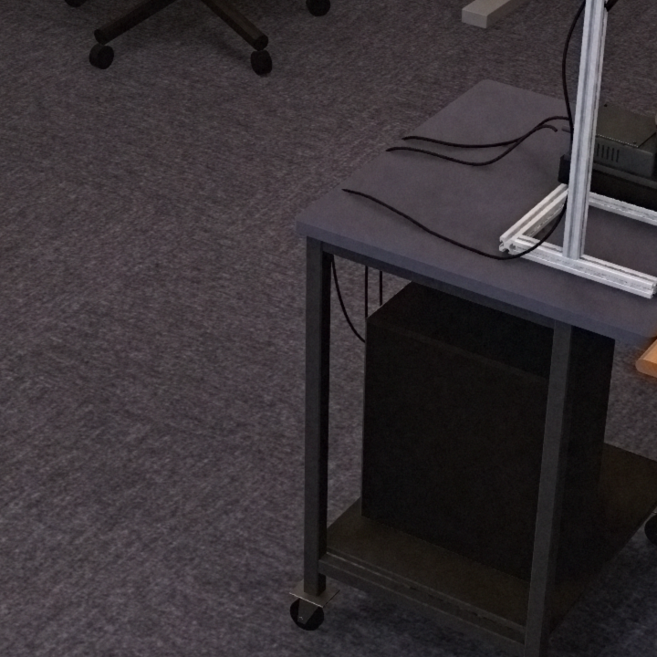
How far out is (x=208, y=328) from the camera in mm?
3479

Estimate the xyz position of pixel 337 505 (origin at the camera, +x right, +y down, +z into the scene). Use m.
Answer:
(0.014, 0.282, 3.042)

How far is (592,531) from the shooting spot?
2.741 meters

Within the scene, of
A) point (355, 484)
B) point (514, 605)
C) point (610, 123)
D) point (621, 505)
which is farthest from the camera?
point (355, 484)

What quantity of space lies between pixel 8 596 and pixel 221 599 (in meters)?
0.315

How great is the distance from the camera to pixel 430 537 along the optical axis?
2701mm

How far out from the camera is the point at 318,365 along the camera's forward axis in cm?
252.1

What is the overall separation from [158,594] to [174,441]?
1.279ft

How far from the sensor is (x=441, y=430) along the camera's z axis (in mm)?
2595

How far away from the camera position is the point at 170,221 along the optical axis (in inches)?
149.95

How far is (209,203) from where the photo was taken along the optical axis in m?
3.871

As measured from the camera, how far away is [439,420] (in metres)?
2.588

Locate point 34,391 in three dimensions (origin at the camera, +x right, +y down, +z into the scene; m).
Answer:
(-0.505, 0.108, 3.302)

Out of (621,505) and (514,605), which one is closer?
(514,605)

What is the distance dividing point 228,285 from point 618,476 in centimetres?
102.4

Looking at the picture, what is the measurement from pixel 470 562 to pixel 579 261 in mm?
573

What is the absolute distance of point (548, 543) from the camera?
2.439 metres

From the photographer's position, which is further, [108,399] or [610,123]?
[108,399]

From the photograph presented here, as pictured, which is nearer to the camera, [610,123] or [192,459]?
[610,123]

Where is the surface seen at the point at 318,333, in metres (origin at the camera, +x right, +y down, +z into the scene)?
(-0.012, 0.007, 2.494)

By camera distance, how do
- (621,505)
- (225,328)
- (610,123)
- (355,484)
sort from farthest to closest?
(225,328)
(355,484)
(621,505)
(610,123)

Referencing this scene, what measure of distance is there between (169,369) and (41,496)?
40.9 centimetres

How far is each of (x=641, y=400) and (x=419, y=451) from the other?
2.586 feet
